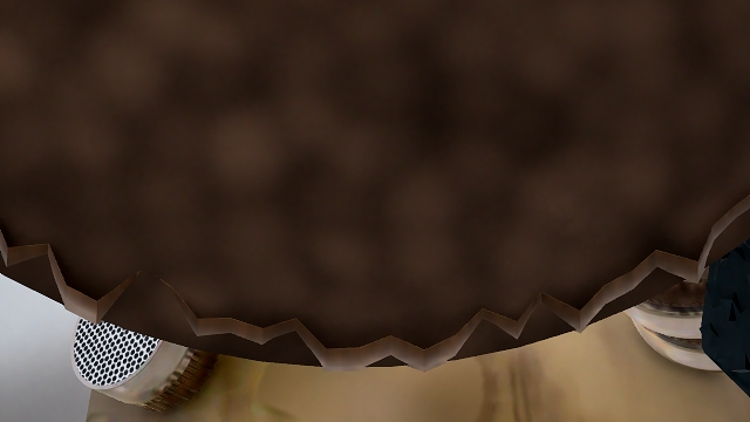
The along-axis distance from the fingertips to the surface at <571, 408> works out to 30.1cm.
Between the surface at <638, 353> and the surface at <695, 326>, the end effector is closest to the surface at <695, 326>.
